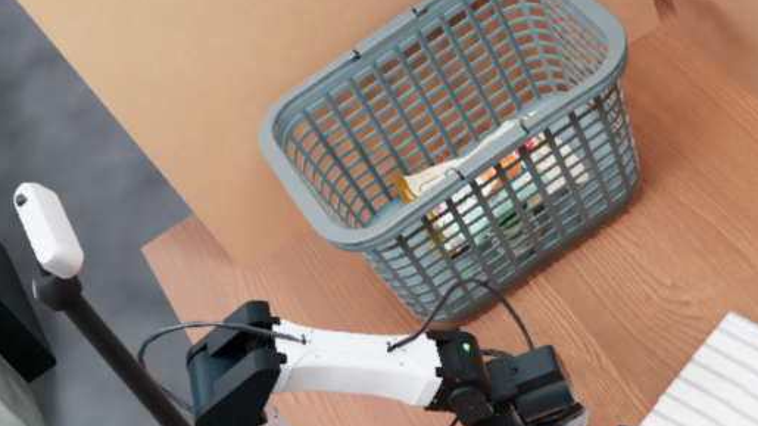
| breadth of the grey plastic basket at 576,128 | 0.43 m |
